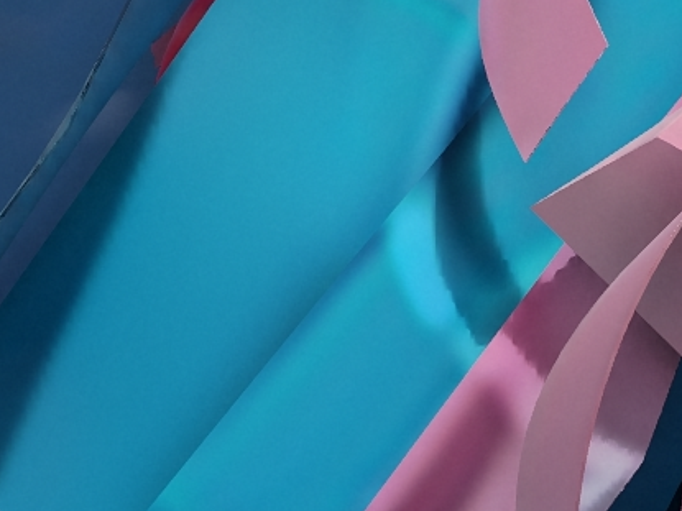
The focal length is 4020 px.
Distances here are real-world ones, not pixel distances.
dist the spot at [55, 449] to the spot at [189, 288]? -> About 2.6 cm
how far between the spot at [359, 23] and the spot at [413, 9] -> About 0.7 cm
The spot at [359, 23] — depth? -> About 49.7 cm
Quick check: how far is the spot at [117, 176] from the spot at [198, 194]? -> About 1.0 cm
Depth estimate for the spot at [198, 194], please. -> About 48.5 cm
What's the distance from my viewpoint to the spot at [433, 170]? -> About 47.1 cm
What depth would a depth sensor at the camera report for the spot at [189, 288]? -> About 48.1 cm
